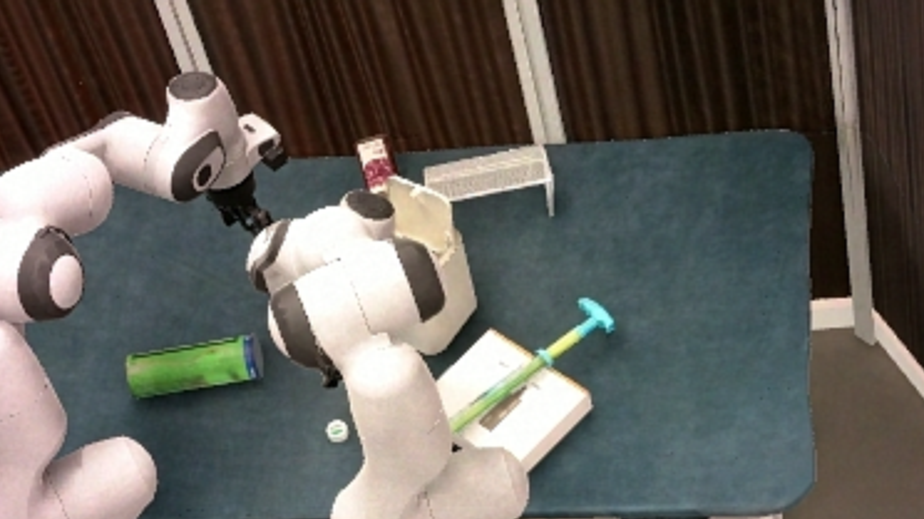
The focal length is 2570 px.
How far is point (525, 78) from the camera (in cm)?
415.8
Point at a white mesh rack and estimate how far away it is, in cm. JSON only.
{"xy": [458, 172], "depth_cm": 404.7}
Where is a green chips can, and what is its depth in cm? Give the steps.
Location: (172, 366)
Opposite edges: (126, 377), (250, 357)
Size in the image = √((250 − 126)² + (377 − 357)²) = 126 px
True size ≈ 19.1 cm
Depth = focal length × true size / size in the image = 2570 × 19.1 / 126 = 389.6 cm
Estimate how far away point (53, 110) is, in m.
4.262
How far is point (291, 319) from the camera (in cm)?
305.7
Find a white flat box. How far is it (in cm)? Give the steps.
Location: (540, 410)
Opposite edges: (505, 397), (546, 451)
Size in the image = √((546 − 505)² + (451 − 397)²) = 68 px
True size ≈ 10.4 cm
Depth = focal length × true size / size in the image = 2570 × 10.4 / 68 = 393.1 cm
